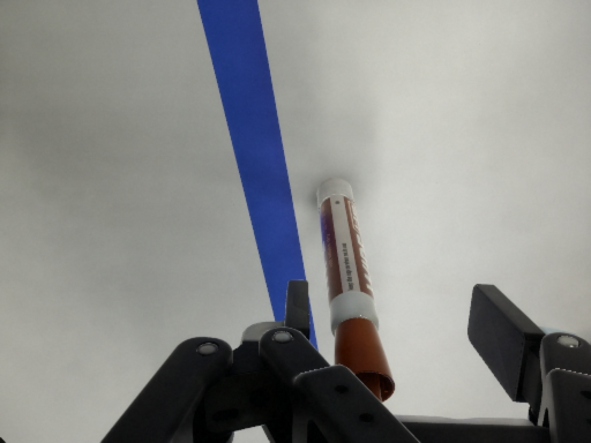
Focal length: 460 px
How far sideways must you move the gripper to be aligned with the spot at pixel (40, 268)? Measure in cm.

left 18

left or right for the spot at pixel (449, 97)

right

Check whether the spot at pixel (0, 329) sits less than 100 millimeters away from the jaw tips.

No

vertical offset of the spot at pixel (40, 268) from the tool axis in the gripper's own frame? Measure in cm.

down 2

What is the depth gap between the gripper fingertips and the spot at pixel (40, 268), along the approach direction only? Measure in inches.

4

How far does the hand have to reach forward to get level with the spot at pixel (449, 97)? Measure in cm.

6

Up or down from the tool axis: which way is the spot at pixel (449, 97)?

up

